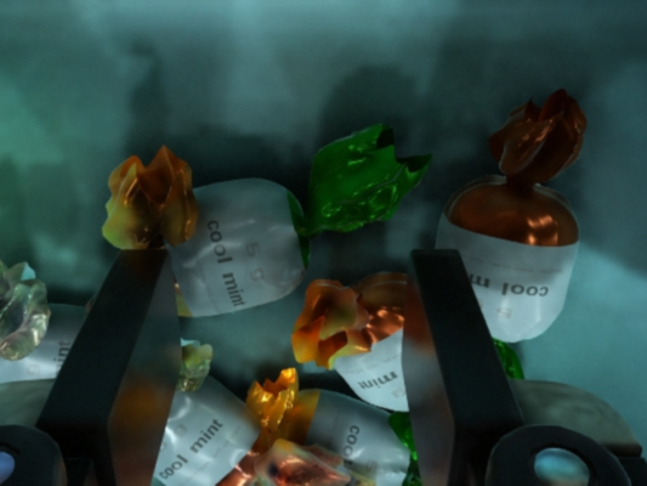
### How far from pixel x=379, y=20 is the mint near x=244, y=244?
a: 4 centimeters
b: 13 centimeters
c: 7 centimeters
a

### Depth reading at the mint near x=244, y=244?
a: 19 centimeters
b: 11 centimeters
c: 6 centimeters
b

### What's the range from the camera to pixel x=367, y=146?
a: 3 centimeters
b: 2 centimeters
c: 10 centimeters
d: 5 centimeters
c

